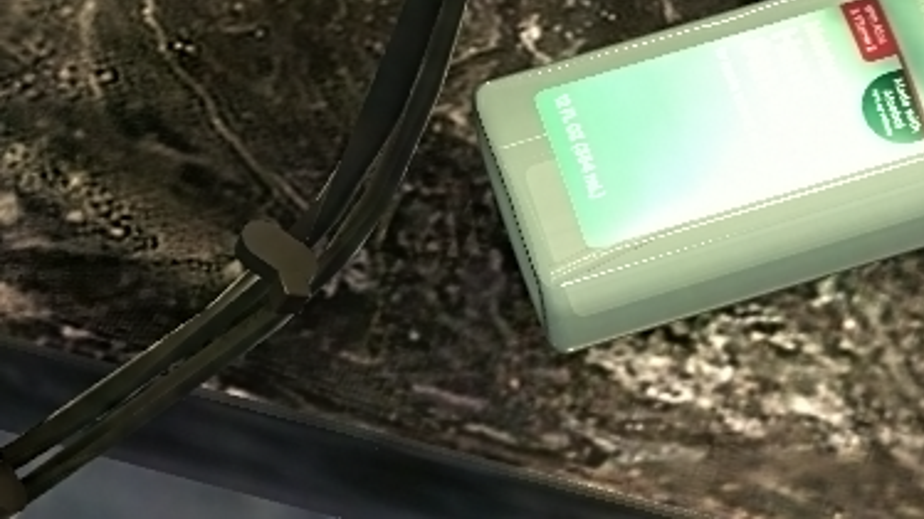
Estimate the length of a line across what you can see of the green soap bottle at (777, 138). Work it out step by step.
True span: about 7.4 cm
Endpoints: (738, 7), (819, 279)
Span in pixels = sqrt((819 - 738)^2 + (279 - 7)^2) = 284 px
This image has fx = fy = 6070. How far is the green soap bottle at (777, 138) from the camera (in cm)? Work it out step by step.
Depth = focal length * true span / span in pixels = 6070 * 7.4 / 284 = 158.2 cm
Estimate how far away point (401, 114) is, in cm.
97.6
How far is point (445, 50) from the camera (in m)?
0.962
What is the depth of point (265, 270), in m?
0.972
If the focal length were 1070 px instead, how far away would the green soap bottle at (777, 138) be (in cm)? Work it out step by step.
Depth = focal length * true span / span in pixels = 1070 * 7.4 / 284 = 27.9 cm
